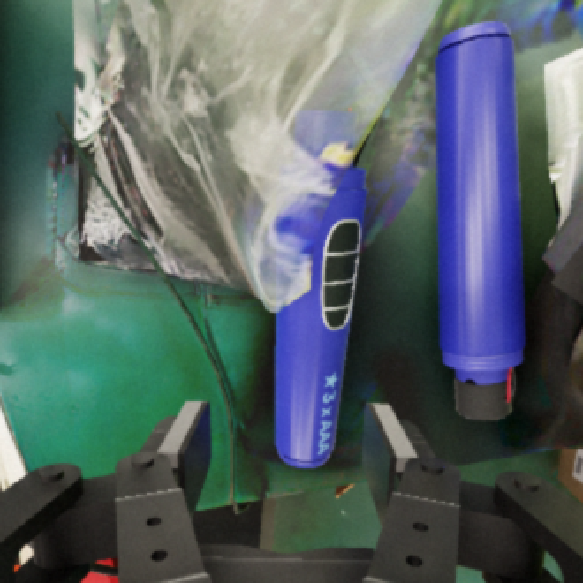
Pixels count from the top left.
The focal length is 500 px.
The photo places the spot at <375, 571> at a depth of 7 cm.
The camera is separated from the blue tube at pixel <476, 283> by 23 cm.
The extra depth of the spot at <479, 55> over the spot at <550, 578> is 12 cm.
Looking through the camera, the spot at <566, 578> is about 8 cm away.
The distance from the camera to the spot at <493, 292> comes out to 23 cm.
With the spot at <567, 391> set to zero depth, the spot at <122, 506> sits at -15 cm.
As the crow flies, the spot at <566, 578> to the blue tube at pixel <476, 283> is 16 cm.
